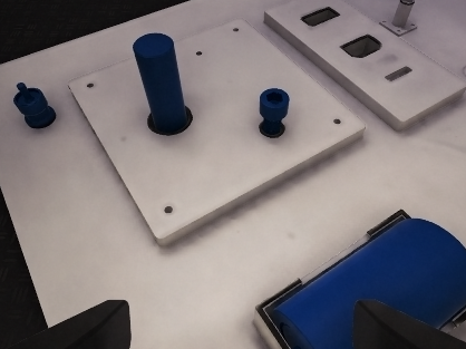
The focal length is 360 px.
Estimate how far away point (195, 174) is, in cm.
15.6
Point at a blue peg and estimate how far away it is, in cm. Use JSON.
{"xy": [152, 65], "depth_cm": 14.1}
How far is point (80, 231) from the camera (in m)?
0.151
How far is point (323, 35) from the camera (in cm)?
21.3
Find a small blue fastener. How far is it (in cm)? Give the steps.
Pixel: (269, 112)
Endpoints: (274, 88), (274, 134)
Size in pixels = 134 - 88 = 46 px
True size ≈ 2.1 cm
Depth = focal length · true size / size in pixels = 360 · 2.1 / 46 = 16.4 cm
